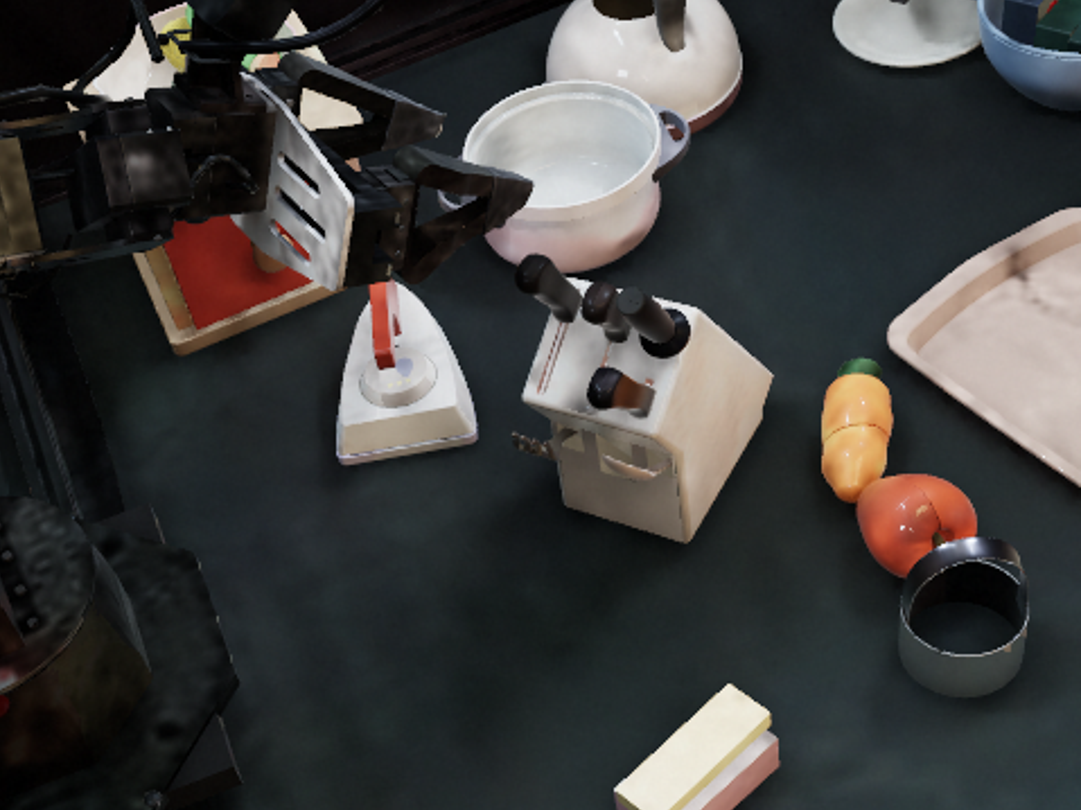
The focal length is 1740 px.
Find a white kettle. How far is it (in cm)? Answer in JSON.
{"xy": [666, 64], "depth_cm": 104.4}
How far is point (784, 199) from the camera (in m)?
1.023
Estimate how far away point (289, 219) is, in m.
0.712
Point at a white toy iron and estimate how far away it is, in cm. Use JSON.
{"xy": [402, 368], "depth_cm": 94.9}
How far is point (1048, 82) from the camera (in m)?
0.985
